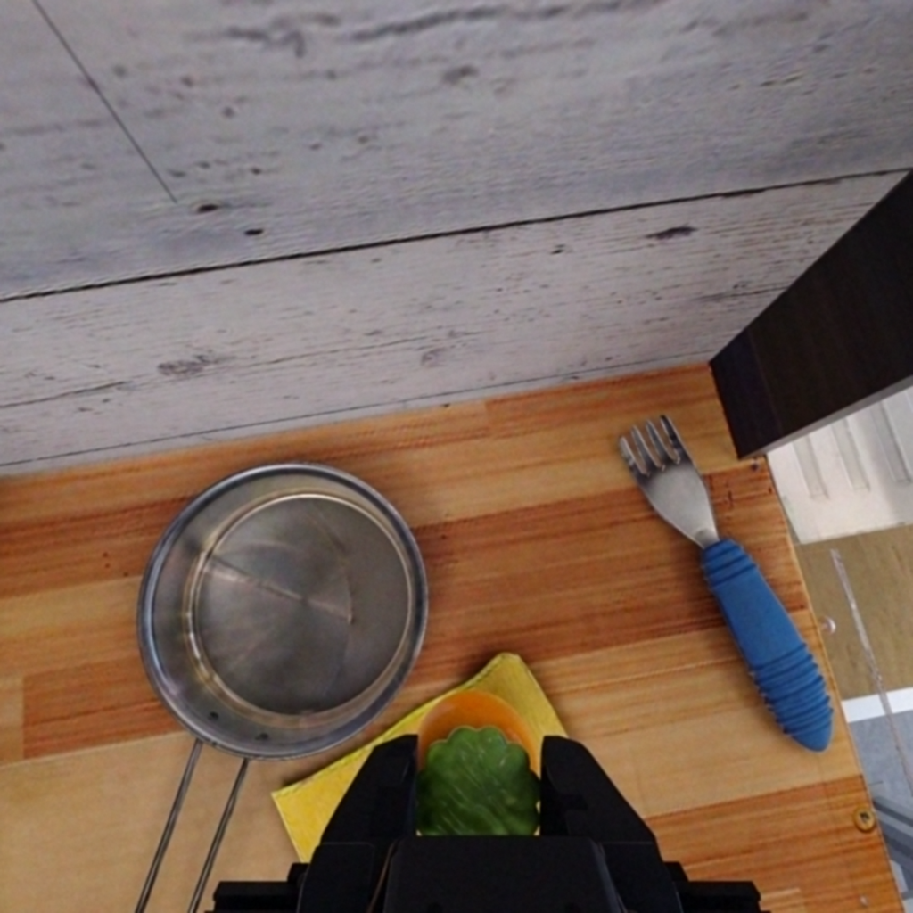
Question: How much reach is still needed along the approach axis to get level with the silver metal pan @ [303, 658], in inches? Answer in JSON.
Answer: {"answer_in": 3.1}

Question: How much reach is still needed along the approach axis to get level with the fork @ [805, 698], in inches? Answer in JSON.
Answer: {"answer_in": 2.5}

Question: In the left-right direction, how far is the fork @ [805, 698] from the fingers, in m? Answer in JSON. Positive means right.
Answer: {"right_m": 0.121}

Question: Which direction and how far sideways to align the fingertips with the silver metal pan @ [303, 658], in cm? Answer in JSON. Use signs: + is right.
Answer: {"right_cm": -6.5}

